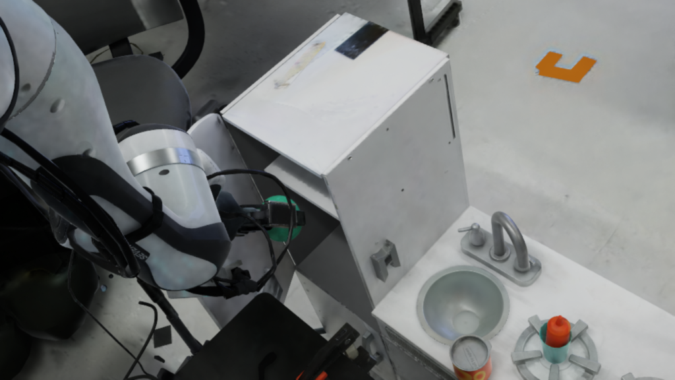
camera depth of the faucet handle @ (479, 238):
1.3 metres
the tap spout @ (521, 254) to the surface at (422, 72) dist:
0.3 metres
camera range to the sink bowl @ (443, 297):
1.3 metres
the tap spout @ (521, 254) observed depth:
1.1 metres
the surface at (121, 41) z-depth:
2.0 metres
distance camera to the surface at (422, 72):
1.1 metres
